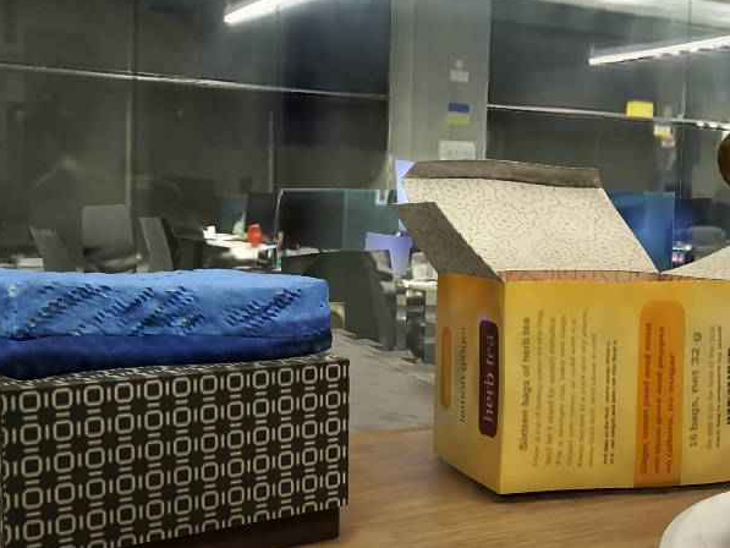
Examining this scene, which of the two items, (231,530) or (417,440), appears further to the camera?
(417,440)

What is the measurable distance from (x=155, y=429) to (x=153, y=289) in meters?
0.04

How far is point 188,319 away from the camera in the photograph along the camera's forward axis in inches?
11.20

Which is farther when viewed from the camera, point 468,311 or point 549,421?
point 468,311

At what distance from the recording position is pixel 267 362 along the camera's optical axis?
0.959 ft

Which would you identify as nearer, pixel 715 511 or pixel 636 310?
pixel 715 511

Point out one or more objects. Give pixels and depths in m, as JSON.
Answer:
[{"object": "patterned box", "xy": [132, 462], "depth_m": 0.265}, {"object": "blue sponge", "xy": [163, 319], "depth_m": 0.281}, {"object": "yellow open carton", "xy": [509, 296], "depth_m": 0.346}]

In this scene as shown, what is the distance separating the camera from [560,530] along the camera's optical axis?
32.5 cm

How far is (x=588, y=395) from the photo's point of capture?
35.9 cm

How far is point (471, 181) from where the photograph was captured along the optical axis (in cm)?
46.7

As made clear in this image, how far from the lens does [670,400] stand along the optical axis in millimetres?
368

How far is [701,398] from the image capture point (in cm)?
37.3

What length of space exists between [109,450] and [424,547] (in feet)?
0.35

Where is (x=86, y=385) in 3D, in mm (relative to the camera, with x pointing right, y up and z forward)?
(-75, -30, 256)

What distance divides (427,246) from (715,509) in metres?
0.16

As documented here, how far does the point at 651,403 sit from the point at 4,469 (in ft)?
0.77

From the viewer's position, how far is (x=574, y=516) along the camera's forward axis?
340mm

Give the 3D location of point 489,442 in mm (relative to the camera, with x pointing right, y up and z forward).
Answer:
(47, -63, 358)
